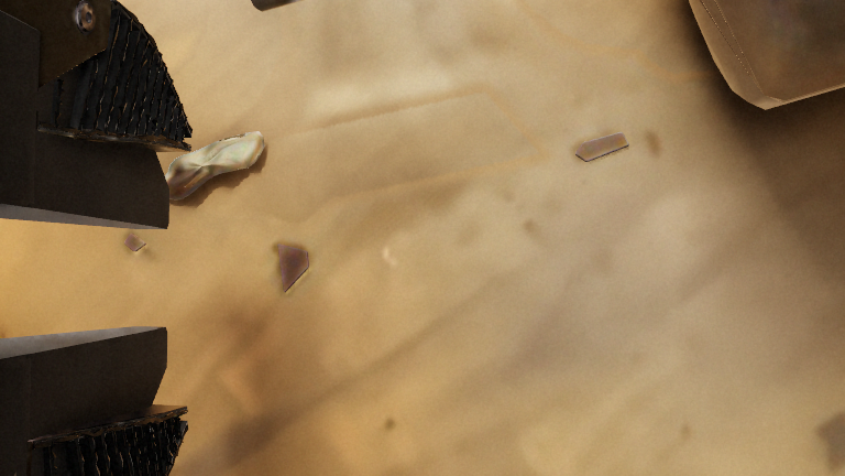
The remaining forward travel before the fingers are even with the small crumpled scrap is 3 cm.
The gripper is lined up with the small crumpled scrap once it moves 1 cm to the right and 3 cm up.
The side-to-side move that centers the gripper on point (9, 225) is 6 cm to the left.
